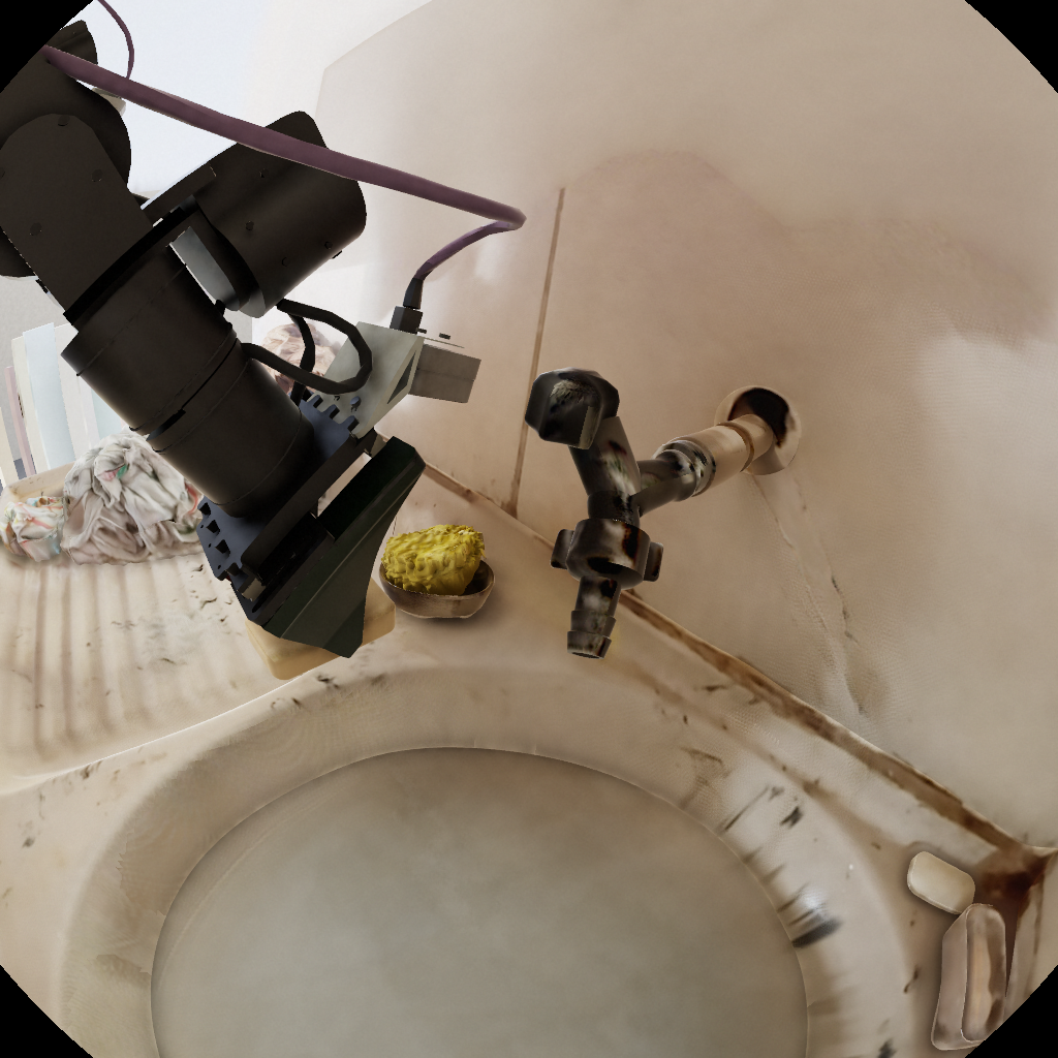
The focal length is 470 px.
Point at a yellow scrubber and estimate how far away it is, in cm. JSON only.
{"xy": [448, 551], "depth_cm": 34.5}
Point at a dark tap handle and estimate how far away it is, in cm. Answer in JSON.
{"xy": [568, 398], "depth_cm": 14.1}
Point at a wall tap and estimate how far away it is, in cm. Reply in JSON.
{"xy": [611, 560], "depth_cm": 13.8}
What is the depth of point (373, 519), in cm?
19.1
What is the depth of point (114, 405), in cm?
11.8
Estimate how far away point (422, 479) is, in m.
0.496
